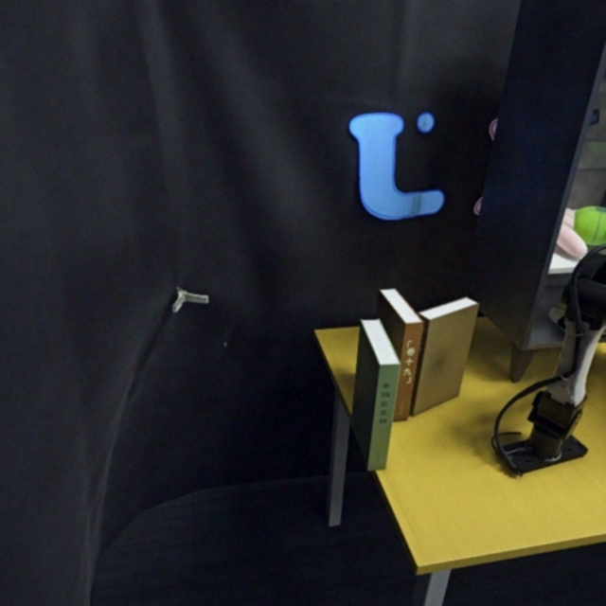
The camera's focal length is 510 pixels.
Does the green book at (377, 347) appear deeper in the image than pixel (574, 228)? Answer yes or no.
No.
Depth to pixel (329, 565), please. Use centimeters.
Estimated at 170 centimeters.
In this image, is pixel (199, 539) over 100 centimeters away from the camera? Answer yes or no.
Yes.
